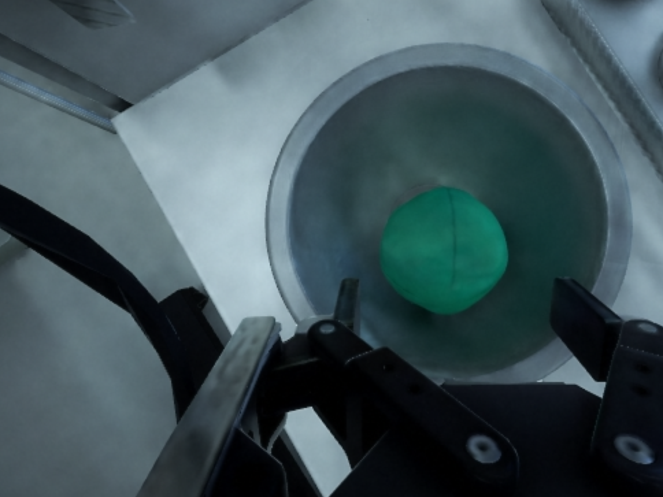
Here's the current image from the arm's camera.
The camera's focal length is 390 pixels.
- Looking at this photo, what's the depth of point (230, 115)? Answer in meters. Leave out the unit.
= 0.186
- Of point (2, 48) and point (400, 327), which has the smaller depth?
= point (2, 48)
- Distance between point (400, 327) and point (323, 163) please
Answer in meters. Leave out the unit.
= 0.097
- As seen in the photo, which lies farther from the camera: point (397, 415) or point (555, 244)?
= point (555, 244)
- How far into the scene is point (219, 303), counting from the camera? Answer in meters. Leave out the unit.
= 0.189
- So how far away from us is point (323, 163) in this picture? Answer in meters. Leave out the unit.
= 0.203
- Could you work out the distance between point (219, 303) and point (2, 48)? Answer in meters. Leave out the unit.
= 0.121
- Measure how far point (555, 244) and point (397, 415) are from each other. Answer in meters. Leave out the unit.
= 0.160
